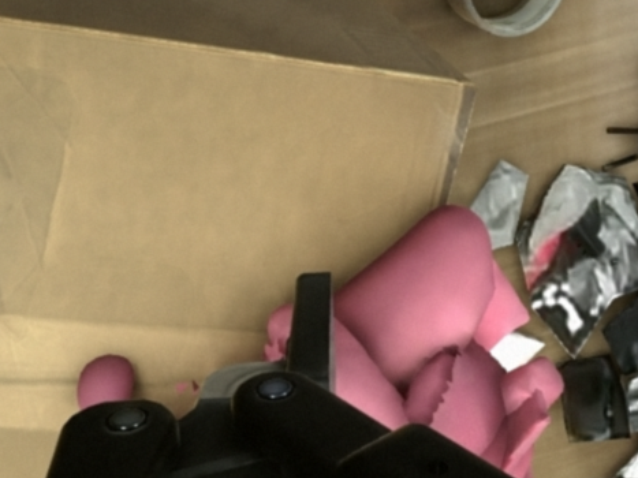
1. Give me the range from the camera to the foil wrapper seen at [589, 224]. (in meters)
about 0.765 m
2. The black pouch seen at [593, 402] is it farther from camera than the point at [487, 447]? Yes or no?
yes
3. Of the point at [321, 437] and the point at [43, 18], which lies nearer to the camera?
the point at [321, 437]
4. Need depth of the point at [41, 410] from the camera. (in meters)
about 0.460 m
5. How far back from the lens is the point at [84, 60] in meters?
about 0.399 m
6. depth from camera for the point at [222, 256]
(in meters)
about 0.445 m
